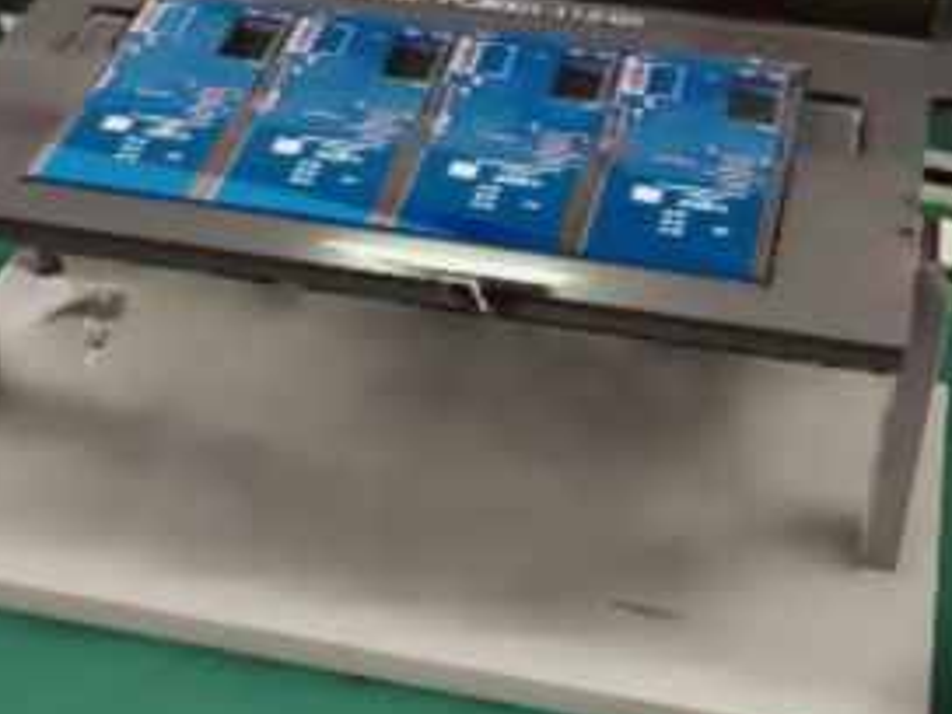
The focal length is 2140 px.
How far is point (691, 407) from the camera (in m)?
0.623
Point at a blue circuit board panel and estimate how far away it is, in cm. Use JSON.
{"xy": [680, 173], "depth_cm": 53.1}
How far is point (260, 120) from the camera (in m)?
0.553
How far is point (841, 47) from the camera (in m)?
0.587
